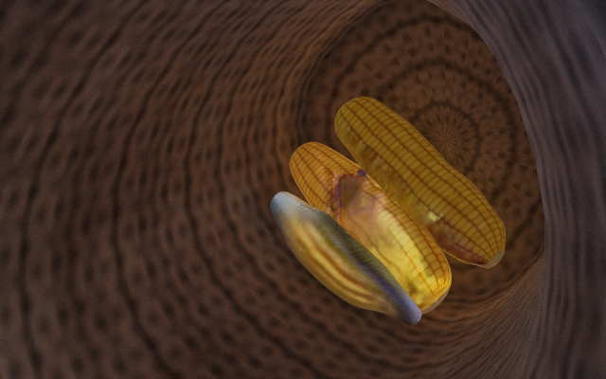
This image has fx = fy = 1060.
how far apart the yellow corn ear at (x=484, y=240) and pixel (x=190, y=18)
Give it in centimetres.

26.4 centimeters

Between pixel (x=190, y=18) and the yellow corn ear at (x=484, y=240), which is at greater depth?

The yellow corn ear at (x=484, y=240).

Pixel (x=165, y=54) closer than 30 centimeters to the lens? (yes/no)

No

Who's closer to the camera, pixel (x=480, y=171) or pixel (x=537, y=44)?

pixel (x=537, y=44)

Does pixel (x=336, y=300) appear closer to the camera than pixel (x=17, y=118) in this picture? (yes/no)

No

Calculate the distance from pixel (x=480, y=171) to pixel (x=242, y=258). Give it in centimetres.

Roughly 19.0 centimeters.

